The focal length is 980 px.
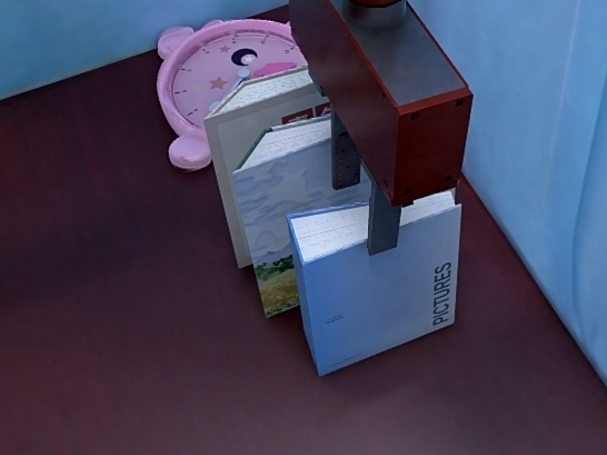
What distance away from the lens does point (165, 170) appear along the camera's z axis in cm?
93.8

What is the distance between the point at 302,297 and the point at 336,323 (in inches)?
1.24

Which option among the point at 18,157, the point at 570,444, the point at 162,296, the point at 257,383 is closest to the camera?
the point at 570,444

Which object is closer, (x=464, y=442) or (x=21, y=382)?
(x=464, y=442)

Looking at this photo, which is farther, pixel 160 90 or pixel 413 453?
pixel 160 90

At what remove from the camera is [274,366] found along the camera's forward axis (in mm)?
793

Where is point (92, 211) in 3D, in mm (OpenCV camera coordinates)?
(-195, -14, 913)

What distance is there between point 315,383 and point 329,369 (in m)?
0.016

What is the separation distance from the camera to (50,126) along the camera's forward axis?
0.988 m

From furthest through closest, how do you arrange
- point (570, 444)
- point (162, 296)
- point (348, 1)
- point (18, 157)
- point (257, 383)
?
1. point (18, 157)
2. point (162, 296)
3. point (257, 383)
4. point (570, 444)
5. point (348, 1)

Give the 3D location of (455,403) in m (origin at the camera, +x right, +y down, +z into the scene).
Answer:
(0.118, 0.137, 0.758)

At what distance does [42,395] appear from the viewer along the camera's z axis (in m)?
0.796

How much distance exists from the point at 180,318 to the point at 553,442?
32.0cm

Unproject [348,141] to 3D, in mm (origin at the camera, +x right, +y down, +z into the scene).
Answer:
(31, -58, 663)

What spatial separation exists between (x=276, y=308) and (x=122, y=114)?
11.71 inches

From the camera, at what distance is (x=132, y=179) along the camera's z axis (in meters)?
0.934

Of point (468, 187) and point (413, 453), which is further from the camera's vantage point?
point (468, 187)

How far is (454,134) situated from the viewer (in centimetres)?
52.0

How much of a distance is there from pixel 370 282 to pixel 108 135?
15.04 inches

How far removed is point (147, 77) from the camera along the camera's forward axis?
1.022m

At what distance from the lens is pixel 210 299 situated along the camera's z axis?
84.0 centimetres

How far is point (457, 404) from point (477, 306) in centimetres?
9.3

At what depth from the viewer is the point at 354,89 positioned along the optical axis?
0.550 metres
